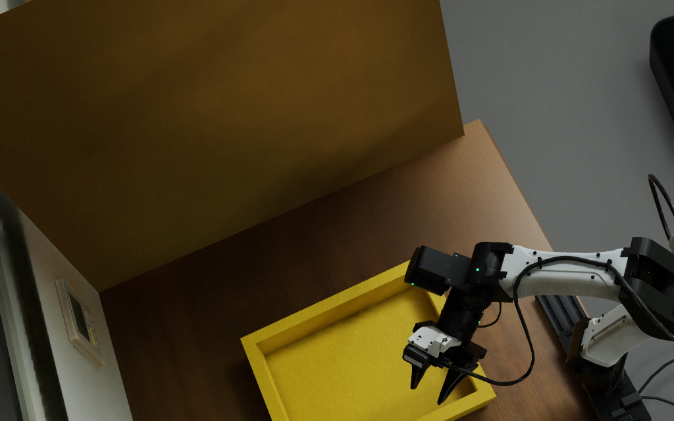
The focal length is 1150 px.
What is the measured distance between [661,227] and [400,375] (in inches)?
44.06

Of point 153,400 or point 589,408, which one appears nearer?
point 589,408

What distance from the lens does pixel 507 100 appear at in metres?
3.10

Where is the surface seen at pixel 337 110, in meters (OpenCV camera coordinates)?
(0.001, -0.172, 1.976)

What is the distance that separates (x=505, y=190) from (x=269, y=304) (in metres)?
0.48

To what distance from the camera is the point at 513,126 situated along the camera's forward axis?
305.1 centimetres

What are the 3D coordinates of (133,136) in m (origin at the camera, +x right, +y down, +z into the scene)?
(-0.326, -0.119, 1.836)

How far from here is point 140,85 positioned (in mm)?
1742

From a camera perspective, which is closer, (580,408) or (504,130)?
(580,408)

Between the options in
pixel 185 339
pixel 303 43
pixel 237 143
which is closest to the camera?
pixel 303 43

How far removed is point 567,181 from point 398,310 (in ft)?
3.47

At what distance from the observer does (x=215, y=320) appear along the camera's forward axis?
2.10 m

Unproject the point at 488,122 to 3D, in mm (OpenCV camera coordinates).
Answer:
(405, -237, 3075)

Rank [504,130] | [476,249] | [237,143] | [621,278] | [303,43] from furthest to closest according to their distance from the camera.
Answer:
[504,130] > [237,143] > [303,43] > [476,249] > [621,278]

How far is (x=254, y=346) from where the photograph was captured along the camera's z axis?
6.543 feet

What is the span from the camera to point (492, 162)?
7.036 ft

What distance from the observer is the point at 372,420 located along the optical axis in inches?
76.35

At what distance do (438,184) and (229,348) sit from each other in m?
0.49

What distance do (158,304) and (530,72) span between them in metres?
1.42

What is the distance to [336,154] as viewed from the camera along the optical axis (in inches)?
82.16

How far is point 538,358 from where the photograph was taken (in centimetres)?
193.7

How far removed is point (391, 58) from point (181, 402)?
0.71m
